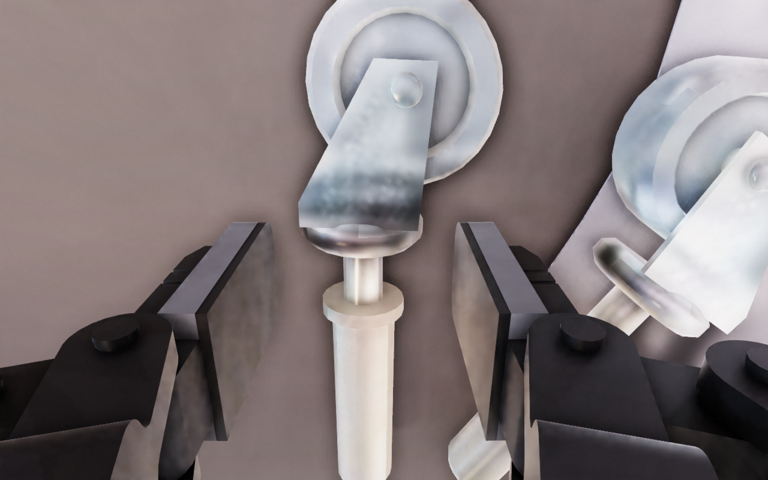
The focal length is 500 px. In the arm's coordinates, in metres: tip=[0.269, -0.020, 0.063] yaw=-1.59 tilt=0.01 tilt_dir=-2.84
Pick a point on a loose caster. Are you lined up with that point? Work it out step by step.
Loose caster: at (428, 87)
Where the gripper would land: (365, 254)
Offset right in the image ≈ 0.012 m
Offset up in the image ≈ 0.035 m
Image right, in the arm's axes = (cos(yaw), sin(yaw)) = (cos(-1.59), sin(-1.59)) = (-0.019, -1.000)
Image up, in the arm's axes = (-sin(yaw), cos(yaw)) = (1.000, -0.019)
Move = offset right · image right + offset up · image up = 0.012 · (-0.019, -1.000) + 0.035 · (1.000, -0.019) = (0.035, -0.013) m
Target = tip + move = (0.269, -0.020) + (0.035, -0.013) = (0.304, -0.033) m
Distance to move = √(0.035² + (-0.013)²) = 0.037 m
Lined up (within 0.02 m)? 0.037 ≥ 0.02, so no
